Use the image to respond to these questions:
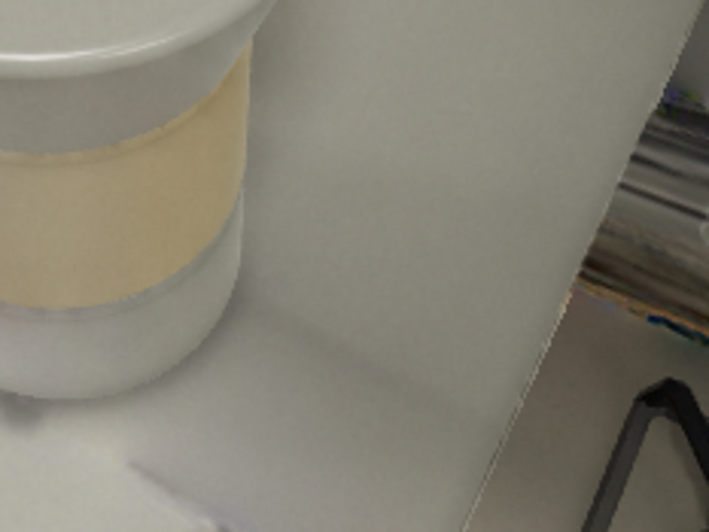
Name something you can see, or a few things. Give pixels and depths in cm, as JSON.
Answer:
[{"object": "food tub", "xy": [25, 345], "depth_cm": 55.1}]

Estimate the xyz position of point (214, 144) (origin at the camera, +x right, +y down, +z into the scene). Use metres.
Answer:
(-0.053, -0.046, 0.487)

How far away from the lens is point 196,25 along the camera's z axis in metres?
0.369

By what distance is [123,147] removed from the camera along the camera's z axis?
1.453ft

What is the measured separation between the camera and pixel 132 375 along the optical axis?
23.42 inches

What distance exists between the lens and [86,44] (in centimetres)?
35.8

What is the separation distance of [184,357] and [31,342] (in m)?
0.087

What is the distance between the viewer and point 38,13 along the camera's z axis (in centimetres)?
36.0

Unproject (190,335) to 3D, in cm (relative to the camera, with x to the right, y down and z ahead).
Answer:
(-7.5, 3.2, 60.2)

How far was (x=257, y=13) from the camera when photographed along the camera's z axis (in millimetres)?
391

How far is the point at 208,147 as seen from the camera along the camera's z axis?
484 mm

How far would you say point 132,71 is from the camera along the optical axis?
0.369m
